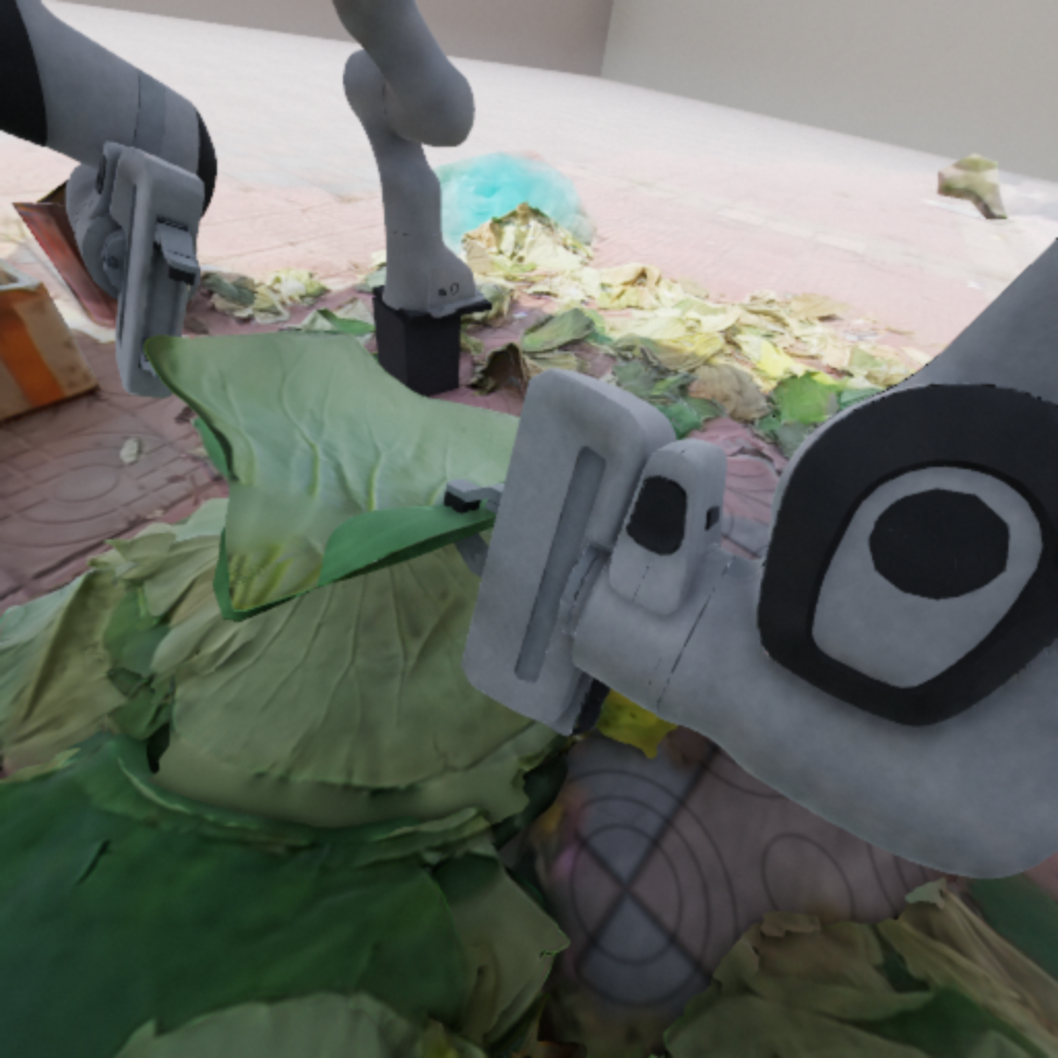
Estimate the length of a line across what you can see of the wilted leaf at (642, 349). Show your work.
Actual size ≈ 23.9 cm
Endpoints: (613, 344), (696, 358)
Size in pixels = √((696 - 613)² + (358 - 344)²) = 84 px
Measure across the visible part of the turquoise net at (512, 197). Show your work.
Actual size ≈ 41.9 cm
Endpoints: (506, 150), (519, 251)
Size in pixels = √((519 - 506)² + (251 - 150)²) = 102 px
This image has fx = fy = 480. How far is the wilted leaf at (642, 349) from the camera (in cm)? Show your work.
Distance = focal length · actual size / size in pixels = 480 · 23.9 / 84 = 136.6 cm
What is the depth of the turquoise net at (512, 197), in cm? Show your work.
Distance = focal length · actual size / size in pixels = 480 · 41.9 / 102 = 197.2 cm
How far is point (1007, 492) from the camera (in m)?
0.133
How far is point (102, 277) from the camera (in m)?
0.441
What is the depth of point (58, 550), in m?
0.733
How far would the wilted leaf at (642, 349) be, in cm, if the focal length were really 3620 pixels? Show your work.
Distance = focal length · actual size / size in pixels = 3620 · 23.9 / 84 = 1030.0 cm
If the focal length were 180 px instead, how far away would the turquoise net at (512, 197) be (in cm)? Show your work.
Distance = focal length · actual size / size in pixels = 180 · 41.9 / 102 = 73.9 cm
